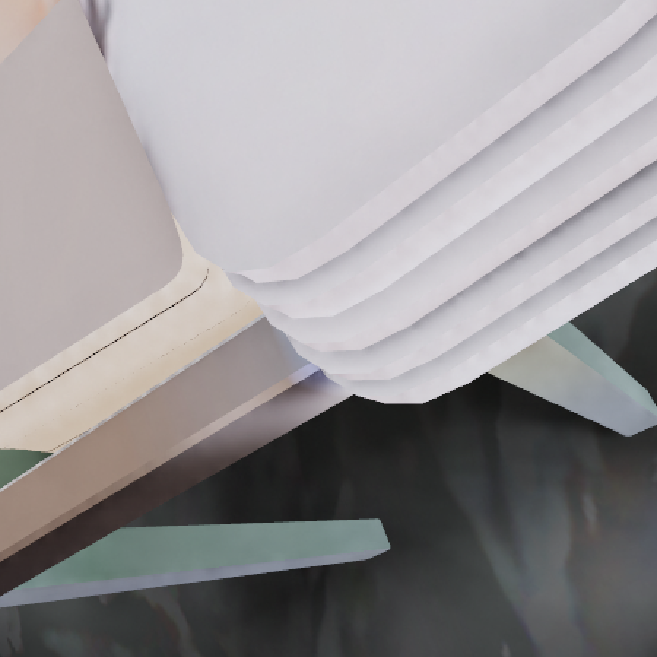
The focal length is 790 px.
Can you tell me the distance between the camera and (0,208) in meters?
0.223

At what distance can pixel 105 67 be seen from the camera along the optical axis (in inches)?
8.31

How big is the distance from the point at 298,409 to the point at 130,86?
0.095 meters

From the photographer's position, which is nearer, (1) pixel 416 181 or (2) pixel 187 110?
(1) pixel 416 181

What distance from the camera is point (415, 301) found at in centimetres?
15.1

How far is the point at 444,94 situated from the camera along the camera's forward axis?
0.135 m

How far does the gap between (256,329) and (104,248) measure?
4.4cm

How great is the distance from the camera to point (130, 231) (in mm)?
196

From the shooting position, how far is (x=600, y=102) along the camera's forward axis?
5.28 inches

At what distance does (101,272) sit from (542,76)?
4.58 inches

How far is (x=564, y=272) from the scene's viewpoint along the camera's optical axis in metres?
0.157

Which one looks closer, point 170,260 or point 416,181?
point 416,181

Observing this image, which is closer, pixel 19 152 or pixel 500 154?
pixel 500 154

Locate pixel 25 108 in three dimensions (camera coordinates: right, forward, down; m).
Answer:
(-0.087, 0.225, -0.063)

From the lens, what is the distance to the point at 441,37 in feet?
0.452

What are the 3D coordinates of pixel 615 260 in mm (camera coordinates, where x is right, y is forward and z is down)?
(53, 154, -12)

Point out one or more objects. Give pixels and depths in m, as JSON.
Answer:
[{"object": "white foam sheets", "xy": [618, 75], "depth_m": 0.132}]
